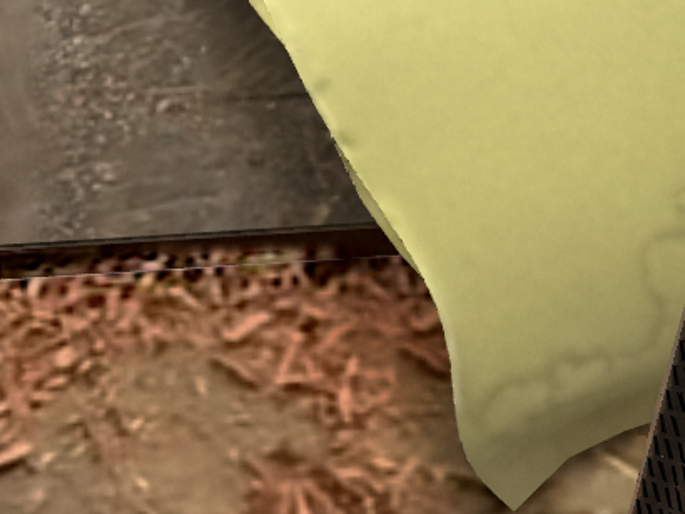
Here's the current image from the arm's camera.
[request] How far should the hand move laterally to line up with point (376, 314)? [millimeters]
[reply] I'd say 44 mm to the right.
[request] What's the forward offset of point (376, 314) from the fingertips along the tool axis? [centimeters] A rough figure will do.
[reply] Roughly 13 cm ahead of the tips.
